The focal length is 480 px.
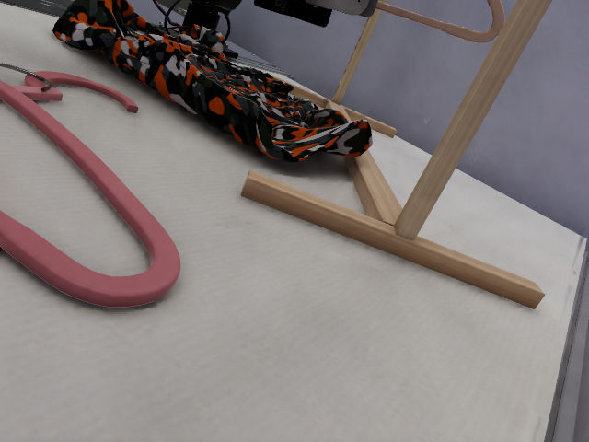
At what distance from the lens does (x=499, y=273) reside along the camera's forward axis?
396 mm

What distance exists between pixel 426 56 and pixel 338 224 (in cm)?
75.3

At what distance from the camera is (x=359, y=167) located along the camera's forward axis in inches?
20.74

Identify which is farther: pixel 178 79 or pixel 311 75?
pixel 311 75

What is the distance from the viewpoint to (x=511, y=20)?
1.059ft

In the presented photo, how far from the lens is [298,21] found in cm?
115.5

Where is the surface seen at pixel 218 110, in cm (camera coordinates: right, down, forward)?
(-7.1, -10.4, 45.2)

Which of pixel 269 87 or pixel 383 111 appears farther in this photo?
pixel 383 111

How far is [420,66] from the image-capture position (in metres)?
1.008

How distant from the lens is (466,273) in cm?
39.0

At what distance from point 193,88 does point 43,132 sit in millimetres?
177

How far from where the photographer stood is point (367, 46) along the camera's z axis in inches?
41.97

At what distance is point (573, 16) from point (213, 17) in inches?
25.37

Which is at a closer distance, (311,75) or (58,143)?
(58,143)

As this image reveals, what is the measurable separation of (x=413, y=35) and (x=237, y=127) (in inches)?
27.58

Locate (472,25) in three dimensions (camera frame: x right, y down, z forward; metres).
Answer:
(0.347, -0.381, 0.943)

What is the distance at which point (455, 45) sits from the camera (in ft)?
3.166
